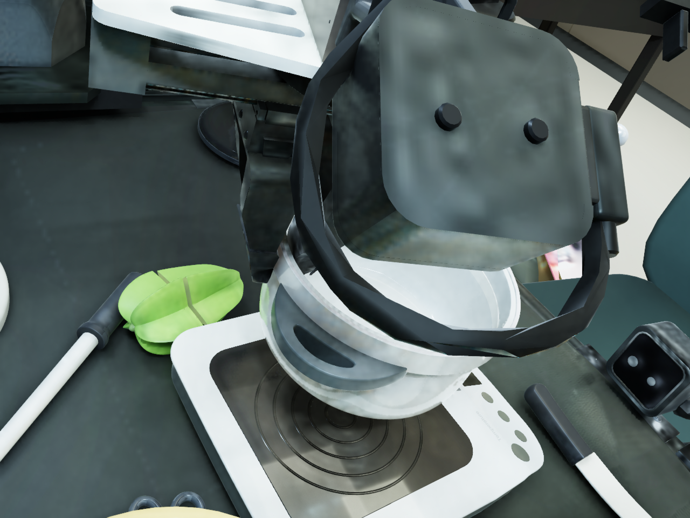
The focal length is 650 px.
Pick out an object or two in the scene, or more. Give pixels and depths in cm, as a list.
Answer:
- rod (36,403): 31.8 cm
- toy star fruit (152,303): 35.5 cm
- toy knife (565,433): 40.1 cm

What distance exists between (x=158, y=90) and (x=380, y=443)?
0.215m

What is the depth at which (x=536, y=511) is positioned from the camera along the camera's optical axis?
36.9 centimetres

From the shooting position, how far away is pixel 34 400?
1.046ft

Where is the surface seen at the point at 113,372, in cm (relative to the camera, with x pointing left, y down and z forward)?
(12.8, 6.3, 35.9)

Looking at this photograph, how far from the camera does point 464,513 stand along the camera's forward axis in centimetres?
31.4

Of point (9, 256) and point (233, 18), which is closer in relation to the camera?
point (233, 18)

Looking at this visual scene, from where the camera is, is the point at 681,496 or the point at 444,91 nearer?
the point at 444,91

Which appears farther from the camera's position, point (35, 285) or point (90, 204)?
point (90, 204)

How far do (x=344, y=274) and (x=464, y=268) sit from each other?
0.043 m

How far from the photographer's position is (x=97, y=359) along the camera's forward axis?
362 millimetres

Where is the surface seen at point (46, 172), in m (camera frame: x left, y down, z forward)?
(0.218, -0.063, 0.471)

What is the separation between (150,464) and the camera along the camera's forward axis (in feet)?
1.062

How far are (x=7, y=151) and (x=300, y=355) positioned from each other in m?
0.354

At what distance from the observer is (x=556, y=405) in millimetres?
414

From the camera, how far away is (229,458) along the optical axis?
300 mm

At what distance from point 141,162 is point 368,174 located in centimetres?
43.4

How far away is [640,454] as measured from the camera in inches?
16.83
